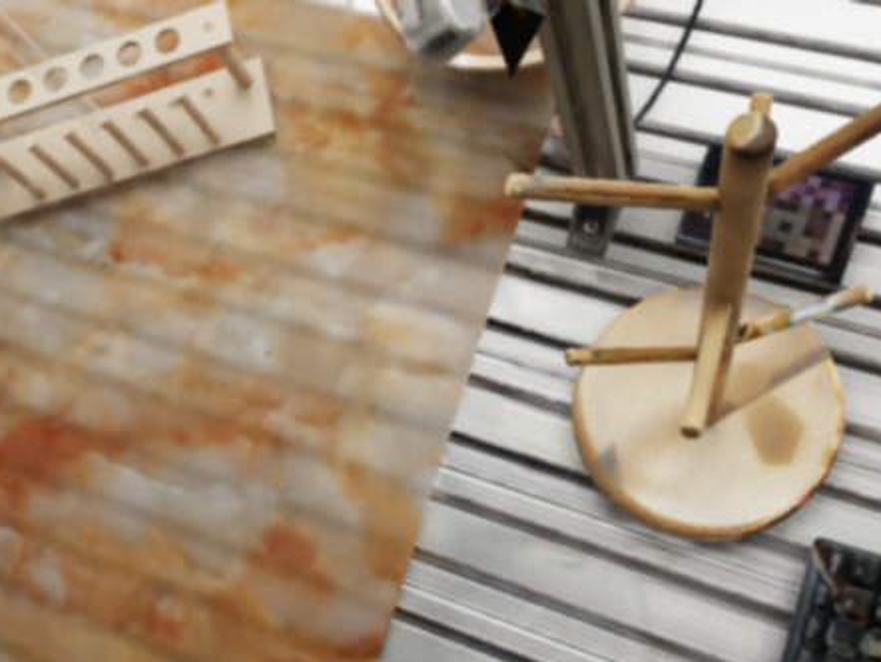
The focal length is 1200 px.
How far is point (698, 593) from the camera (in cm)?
73.2
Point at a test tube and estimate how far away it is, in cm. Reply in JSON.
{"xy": [40, 60], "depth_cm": 81.3}
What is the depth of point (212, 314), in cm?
86.1
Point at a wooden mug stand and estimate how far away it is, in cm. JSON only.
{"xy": [702, 439], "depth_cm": 72.4}
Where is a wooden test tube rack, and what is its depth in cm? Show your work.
Location: (58, 156)
Edges: (79, 50), (123, 183)
Span in pixels = sqrt((123 - 79)^2 + (183 - 50)^2) = 140 px
Actual span: about 10.3 cm
Depth = focal length * actual span / span in pixels = 1200 * 10.3 / 140 = 88.3 cm
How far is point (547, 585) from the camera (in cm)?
74.7
